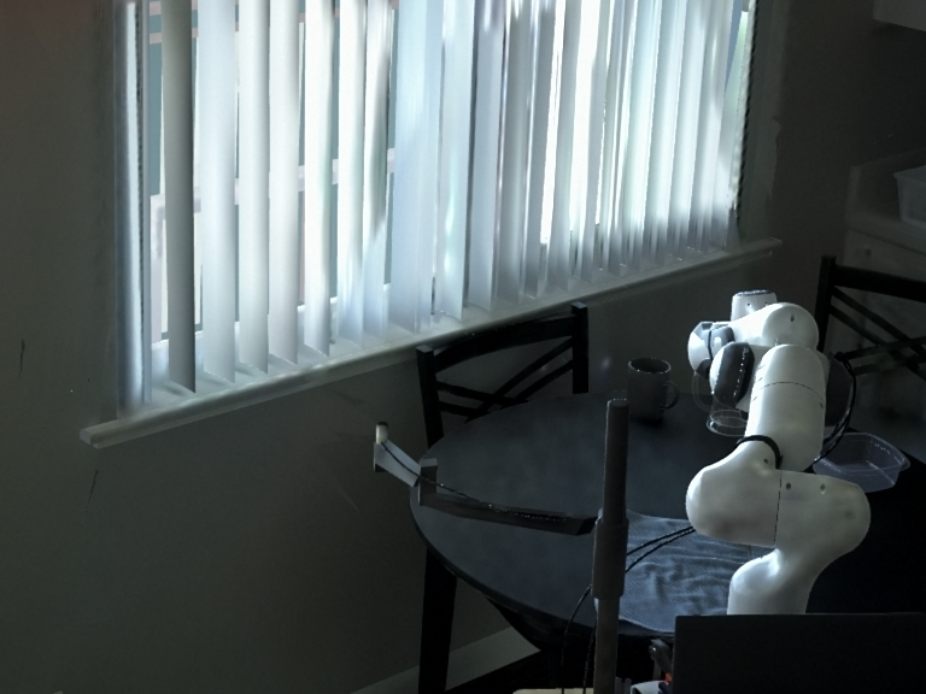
(1) Tell me how wide the dark gray mug located at column 649, row 406 is.
(A) 0.07 metres
(B) 0.02 metres
(C) 0.11 metres
(D) 0.04 metres
Solution: (C)
(2) So how far away from us is the chair located at column 444, row 359 in this picture?
(A) 8.00 metres
(B) 15.57 metres
(C) 30.29 metres
(D) 4.11 metres
Solution: (D)
(3) How far apart, point to point, are the dark gray mug located at column 649, row 406 and the chair located at column 444, row 359?
(A) 0.70 metres
(B) 0.43 metres
Solution: (B)
